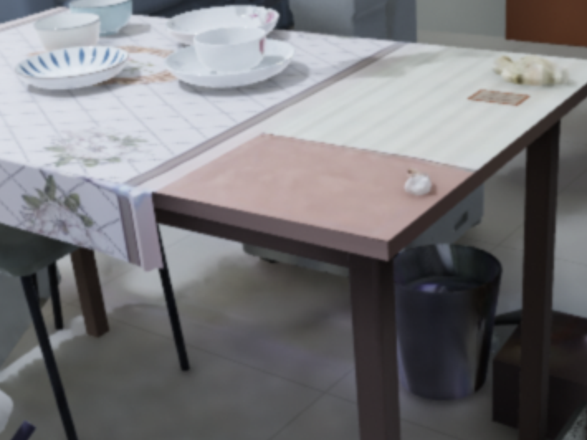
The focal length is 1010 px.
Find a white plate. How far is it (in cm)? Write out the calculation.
Position in the image: (108, 63)
Edges: (18, 74), (127, 61)
Apparent size = sqrt((127 - 18)**2 + (74 - 61)**2) = 110 px
Real size ~ 17.1 cm
Depth = focal length * real size / apparent size = 1010 * 17.1 / 110 = 157.0 cm
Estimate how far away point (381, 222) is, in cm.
109.7
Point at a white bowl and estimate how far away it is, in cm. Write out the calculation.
Position in the image: (240, 48)
Edges: (195, 50), (264, 50)
Apparent size = 264 - 195 = 69 px
Real size ~ 10.8 cm
Depth = focal length * real size / apparent size = 1010 * 10.8 / 69 = 158.1 cm
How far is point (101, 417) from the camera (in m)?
2.108
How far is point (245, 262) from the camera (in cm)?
270.5
